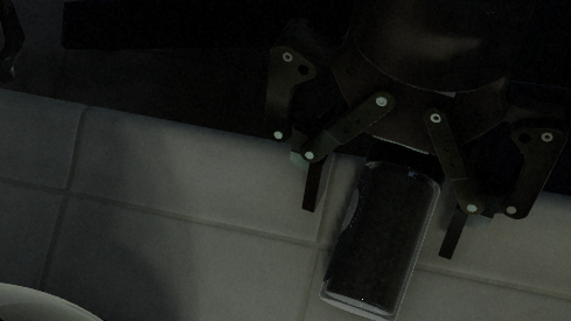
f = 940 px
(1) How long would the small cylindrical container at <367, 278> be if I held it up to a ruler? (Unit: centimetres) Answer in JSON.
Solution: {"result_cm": 8.1}
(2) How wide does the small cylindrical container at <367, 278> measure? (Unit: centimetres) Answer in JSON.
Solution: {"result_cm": 4.3}
